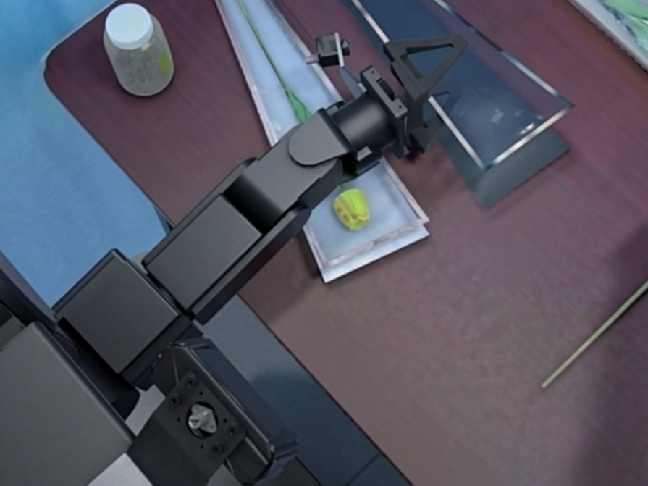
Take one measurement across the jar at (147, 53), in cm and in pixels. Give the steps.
Real size: about 6.1 cm
Opposite edges: (112, 66), (168, 47)
Size in the image = sqrt((168 - 112)^2 + (66 - 47)^2) = 59 px
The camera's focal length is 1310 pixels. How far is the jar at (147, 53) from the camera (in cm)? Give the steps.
Distance = focal length * real size / size in the image = 1310 * 6.1 / 59 = 135.4 cm
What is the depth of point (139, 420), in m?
2.02
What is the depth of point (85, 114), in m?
1.42
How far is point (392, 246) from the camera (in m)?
1.35
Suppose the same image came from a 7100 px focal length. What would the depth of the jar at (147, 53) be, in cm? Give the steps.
Distance = focal length * real size / size in the image = 7100 * 6.1 / 59 = 734.1 cm
